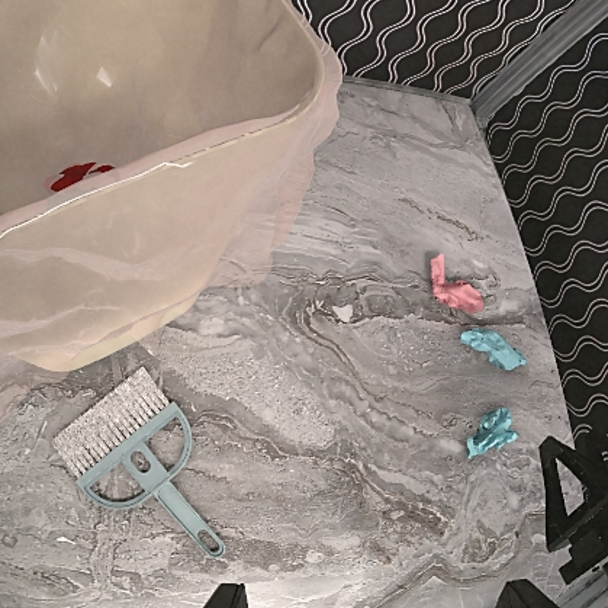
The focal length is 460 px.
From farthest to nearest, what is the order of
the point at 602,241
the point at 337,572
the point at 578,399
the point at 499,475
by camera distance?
1. the point at 578,399
2. the point at 602,241
3. the point at 499,475
4. the point at 337,572

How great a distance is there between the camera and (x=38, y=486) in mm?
307

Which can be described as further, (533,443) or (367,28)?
(367,28)

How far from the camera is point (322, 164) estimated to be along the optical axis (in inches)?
19.37

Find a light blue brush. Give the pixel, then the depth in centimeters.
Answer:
[157, 481], 33.6 centimeters

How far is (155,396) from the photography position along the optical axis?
0.36 m

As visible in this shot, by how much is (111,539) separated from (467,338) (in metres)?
0.39

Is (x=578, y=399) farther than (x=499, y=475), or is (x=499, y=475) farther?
(x=578, y=399)

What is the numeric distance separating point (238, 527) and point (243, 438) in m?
0.08

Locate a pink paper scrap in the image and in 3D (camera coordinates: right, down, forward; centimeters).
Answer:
(462, 293), at (17.0, -1.3, 47.5)

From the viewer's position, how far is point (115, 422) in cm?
34.1

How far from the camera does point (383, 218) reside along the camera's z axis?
0.49 meters

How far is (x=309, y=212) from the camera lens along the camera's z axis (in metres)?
0.47

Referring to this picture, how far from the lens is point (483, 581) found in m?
0.40

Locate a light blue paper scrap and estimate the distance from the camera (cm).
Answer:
(505, 360), 47.3 cm

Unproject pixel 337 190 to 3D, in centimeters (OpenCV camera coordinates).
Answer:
(3.5, -12.3, 48.7)

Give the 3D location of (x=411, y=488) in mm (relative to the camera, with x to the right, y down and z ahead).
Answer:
(103, 177, 409)

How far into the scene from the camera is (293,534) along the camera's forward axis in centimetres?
36.1

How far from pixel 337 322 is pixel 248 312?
86mm

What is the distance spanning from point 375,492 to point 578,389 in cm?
36.1
